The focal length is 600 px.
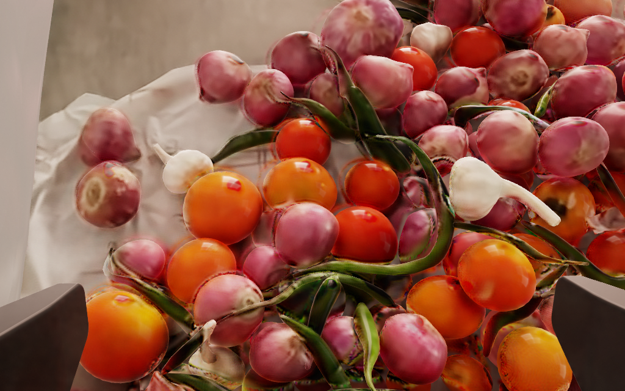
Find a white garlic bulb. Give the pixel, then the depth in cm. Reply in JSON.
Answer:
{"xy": [472, 203], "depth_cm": 35.1}

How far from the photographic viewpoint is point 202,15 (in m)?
0.547

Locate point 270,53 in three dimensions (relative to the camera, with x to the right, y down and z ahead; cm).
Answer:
(-3.7, -12.4, 52.4)

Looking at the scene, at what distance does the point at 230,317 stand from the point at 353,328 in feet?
0.239

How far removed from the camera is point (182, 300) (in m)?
0.383

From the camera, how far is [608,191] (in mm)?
400

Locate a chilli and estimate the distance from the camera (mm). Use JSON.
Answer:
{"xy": [472, 227], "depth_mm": 368}

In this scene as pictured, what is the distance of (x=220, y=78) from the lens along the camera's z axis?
46.7 centimetres

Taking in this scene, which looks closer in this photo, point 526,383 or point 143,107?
point 526,383

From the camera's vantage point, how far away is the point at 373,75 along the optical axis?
43.0 cm

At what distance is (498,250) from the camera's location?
0.343 meters

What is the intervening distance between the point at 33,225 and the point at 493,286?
0.301m

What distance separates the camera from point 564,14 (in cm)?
52.3

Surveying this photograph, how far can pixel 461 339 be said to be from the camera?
394 millimetres

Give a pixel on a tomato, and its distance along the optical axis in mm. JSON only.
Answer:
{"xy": [485, 267], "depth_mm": 339}

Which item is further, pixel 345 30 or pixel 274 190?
pixel 345 30

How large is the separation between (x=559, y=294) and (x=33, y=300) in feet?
0.297

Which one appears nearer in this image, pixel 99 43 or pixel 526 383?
pixel 526 383

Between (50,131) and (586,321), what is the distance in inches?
16.98

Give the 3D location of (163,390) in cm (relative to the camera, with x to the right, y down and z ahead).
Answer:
(-8.2, 10.7, 32.8)
